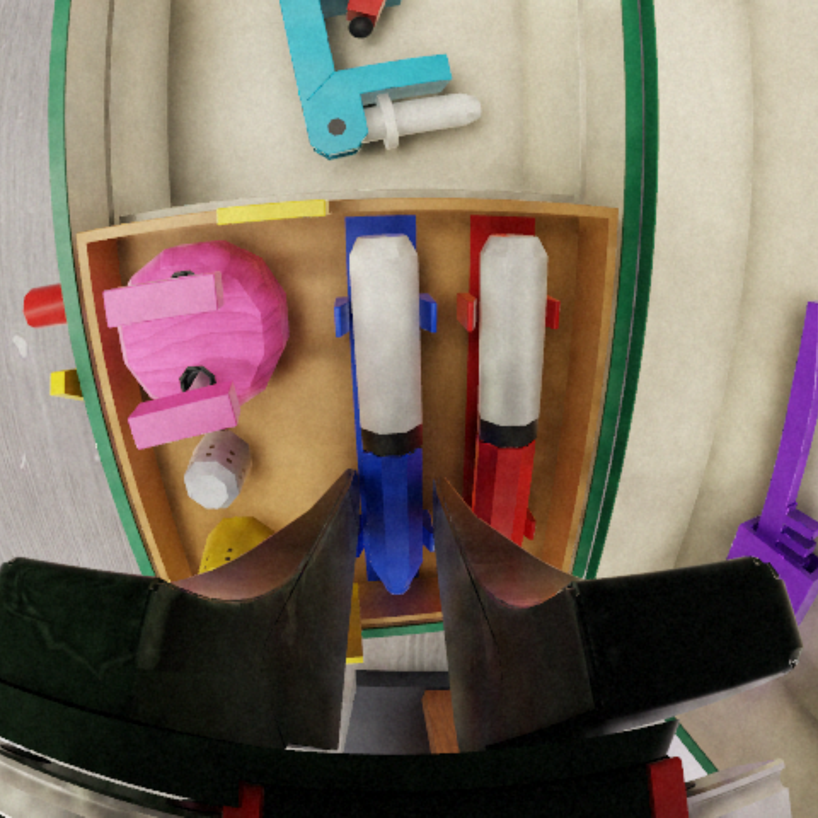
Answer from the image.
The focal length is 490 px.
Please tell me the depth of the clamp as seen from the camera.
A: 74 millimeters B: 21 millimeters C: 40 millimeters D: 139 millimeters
D
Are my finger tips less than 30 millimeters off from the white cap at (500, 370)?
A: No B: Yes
A
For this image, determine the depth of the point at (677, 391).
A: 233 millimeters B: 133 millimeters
B
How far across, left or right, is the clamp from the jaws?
left 10 millimeters
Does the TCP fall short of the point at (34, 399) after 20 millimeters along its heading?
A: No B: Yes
B
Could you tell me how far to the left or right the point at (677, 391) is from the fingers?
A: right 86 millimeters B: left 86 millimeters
A
